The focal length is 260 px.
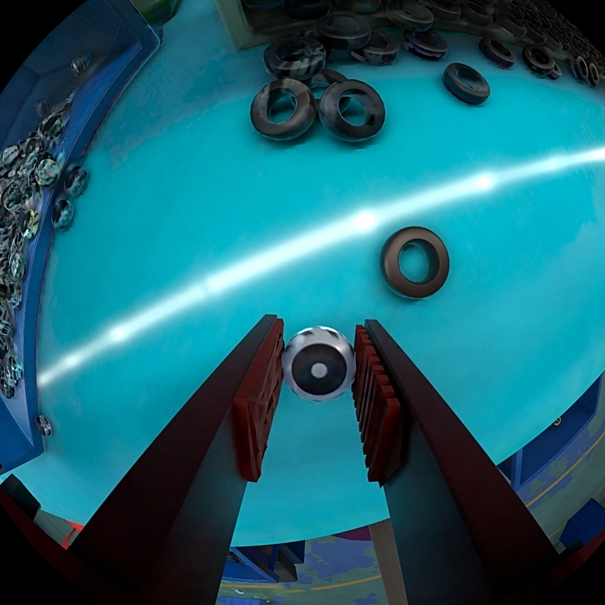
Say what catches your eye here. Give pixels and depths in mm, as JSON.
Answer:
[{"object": "silver wheel hub", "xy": [320, 378], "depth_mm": 71}, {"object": "black rubber tyre", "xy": [437, 255], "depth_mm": 112}]

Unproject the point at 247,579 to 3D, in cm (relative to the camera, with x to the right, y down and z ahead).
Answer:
(-13.8, 62.7, 33.6)

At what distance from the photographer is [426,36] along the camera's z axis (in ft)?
0.34

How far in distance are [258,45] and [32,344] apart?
30.4cm

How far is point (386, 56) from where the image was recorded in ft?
0.35

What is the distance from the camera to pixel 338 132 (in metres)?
0.11

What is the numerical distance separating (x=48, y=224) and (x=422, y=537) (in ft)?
0.84

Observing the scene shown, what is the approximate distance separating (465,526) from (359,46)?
0.20 meters

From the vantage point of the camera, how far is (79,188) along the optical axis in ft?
0.42

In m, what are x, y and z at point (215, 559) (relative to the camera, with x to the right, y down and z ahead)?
(-0.012, 0.035, 0.021)

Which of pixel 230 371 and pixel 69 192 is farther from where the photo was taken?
pixel 69 192

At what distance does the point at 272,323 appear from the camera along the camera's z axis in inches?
2.80

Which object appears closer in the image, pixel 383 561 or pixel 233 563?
pixel 383 561

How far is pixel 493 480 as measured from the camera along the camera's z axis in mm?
18

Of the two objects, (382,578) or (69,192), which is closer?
(69,192)

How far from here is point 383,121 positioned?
0.358 feet

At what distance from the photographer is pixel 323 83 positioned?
0.379 feet

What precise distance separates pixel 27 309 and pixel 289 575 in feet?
2.52
